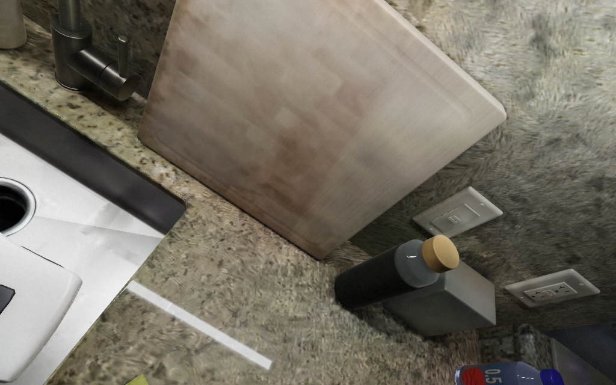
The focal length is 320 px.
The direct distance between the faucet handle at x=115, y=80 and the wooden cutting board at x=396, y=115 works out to 40.5 centimetres.
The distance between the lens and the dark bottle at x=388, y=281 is 47.5 centimetres.
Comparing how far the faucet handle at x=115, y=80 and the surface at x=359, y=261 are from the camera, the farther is the surface at x=359, y=261.
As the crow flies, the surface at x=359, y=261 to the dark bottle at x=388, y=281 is 17.0 centimetres.
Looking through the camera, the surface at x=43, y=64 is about 51.3 centimetres away.
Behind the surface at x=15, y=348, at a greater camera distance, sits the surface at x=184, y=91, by 26.9 centimetres.
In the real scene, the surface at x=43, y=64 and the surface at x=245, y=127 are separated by 35.6 centimetres, point to point.
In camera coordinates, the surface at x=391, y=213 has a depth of 55.9 centimetres.
